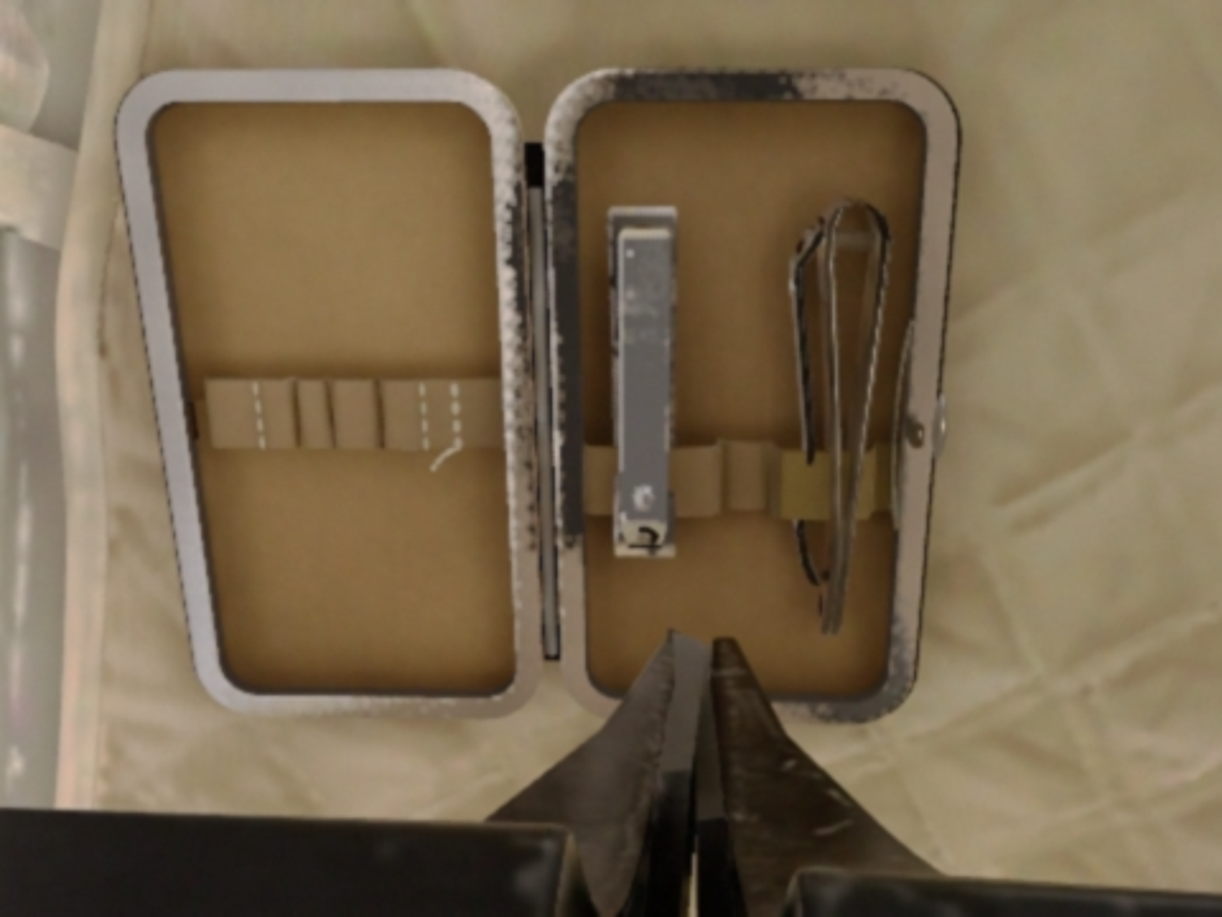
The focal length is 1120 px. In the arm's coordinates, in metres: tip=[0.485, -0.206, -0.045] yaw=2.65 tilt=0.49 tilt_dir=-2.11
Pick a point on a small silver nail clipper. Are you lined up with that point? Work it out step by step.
Small silver nail clipper: at (635, 490)
Spot straight below the gripper: (695, 505)
Error right in the picture: about -0.010 m
Error up in the picture: about 0.006 m
Picture right, in the arm's axes = (cos(yaw), sin(yaw)) = (cos(2.65), sin(2.65)) = (-0.882, 0.472)
Picture up, in the arm's axes = (-sin(yaw), cos(yaw)) = (-0.472, -0.882)
Move = error right * picture right + error up * picture up = -0.010 * (-0.882, 0.472) + 0.006 * (-0.472, -0.882) = (0.006, -0.010) m
New position = tip + move = (0.485, -0.206) + (0.006, -0.010) = (0.491, -0.216) m
Distance to move = sqrt(0.006^2 + (-0.010)^2) = 0.012 m
Lined up (within 0.02 m)? 0.012 < 0.02, so yes
